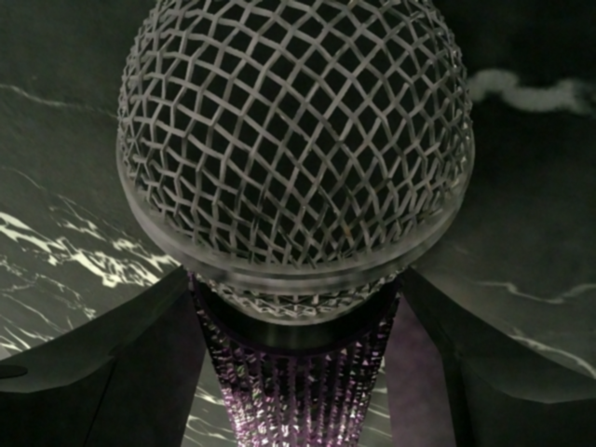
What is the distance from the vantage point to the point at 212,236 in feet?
0.248

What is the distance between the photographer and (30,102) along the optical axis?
6.81 inches

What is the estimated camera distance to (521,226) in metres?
0.132

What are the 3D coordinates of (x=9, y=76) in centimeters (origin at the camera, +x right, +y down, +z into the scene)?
(-7.6, -3.9, 16.8)

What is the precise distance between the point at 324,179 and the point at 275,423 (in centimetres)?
8.2

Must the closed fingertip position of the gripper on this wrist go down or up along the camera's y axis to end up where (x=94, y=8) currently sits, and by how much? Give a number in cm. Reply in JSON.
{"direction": "up", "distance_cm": 5.3}

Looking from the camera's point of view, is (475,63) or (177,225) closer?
(177,225)

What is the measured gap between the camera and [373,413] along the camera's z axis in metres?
0.236

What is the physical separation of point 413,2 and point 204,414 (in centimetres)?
28.7

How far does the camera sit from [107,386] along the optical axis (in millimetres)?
83

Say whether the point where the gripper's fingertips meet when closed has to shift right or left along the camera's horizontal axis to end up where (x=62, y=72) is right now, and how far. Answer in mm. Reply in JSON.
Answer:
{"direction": "left", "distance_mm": 58}

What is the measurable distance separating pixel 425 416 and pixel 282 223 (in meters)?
0.046

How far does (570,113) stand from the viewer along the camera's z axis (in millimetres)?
107

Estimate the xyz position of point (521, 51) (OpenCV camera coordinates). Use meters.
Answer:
(0.036, -0.028, 0.102)

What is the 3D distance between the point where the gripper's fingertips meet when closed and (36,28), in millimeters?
81

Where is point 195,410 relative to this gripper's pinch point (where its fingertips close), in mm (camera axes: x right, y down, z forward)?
(-53, 89, 183)

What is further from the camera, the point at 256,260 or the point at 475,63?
the point at 475,63

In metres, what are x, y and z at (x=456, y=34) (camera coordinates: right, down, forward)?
(0.026, -0.031, 0.105)

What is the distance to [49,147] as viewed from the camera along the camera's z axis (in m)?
0.187

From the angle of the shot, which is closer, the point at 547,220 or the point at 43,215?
the point at 547,220

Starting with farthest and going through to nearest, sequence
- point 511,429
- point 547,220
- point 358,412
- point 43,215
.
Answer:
point 43,215, point 358,412, point 547,220, point 511,429

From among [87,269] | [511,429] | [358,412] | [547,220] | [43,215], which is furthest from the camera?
[87,269]

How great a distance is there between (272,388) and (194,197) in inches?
2.33

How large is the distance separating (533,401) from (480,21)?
0.209ft

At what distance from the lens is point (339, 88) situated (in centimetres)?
6.9

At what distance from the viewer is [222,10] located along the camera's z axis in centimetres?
7.0

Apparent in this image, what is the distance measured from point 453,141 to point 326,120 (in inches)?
0.77
